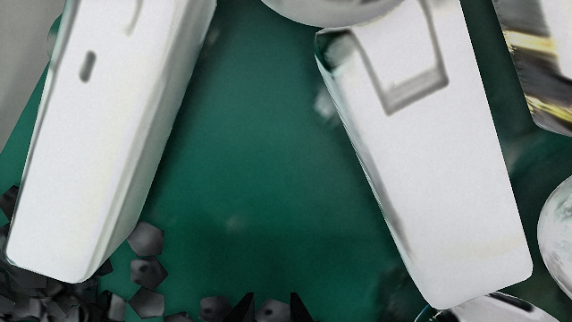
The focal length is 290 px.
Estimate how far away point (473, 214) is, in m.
0.096
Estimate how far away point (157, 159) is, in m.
0.114
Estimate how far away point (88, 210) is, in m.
0.085
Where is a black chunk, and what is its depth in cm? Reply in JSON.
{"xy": [83, 299], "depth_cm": 13.8}
